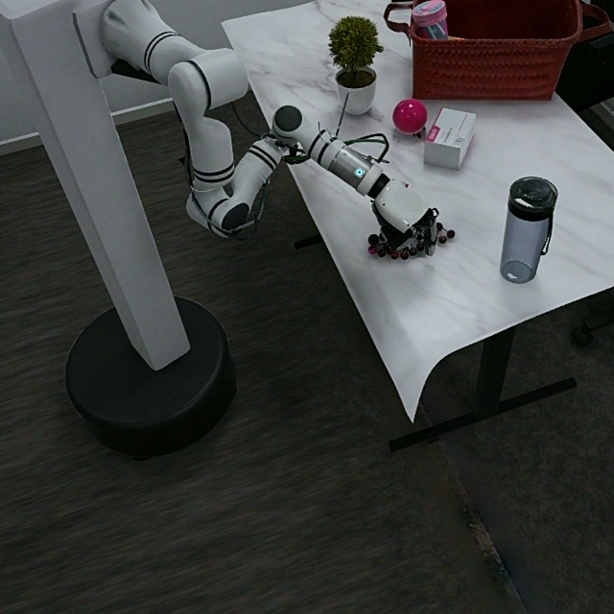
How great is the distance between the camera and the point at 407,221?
132.6cm

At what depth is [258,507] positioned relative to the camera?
76.28 inches

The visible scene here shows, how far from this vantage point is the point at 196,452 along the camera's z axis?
80.86 inches

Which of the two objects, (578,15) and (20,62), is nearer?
(20,62)

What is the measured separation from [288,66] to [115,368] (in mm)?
912

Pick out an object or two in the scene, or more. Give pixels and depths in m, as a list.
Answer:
- potted plant [357,41]: 1.614 m
- clear plastic bottle [517,245]: 1.322 m
- chair [597,320]: 2.116 m
- pink pomegranate [410,120]: 1.654 m

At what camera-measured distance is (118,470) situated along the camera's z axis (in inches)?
80.21

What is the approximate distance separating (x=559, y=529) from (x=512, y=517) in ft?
0.373

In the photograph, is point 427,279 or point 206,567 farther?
point 206,567

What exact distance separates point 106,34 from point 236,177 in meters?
0.323

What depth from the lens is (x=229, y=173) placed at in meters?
1.276

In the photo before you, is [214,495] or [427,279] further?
[214,495]

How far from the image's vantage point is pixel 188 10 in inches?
109.83

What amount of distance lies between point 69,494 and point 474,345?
47.85 inches

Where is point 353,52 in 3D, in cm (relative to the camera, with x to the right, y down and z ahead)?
(10.1, -55.3, 161.9)

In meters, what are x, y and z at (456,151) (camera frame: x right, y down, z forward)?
(0.316, -0.330, 1.579)

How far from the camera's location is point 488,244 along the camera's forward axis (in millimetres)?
1474

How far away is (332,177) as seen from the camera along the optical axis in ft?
5.367
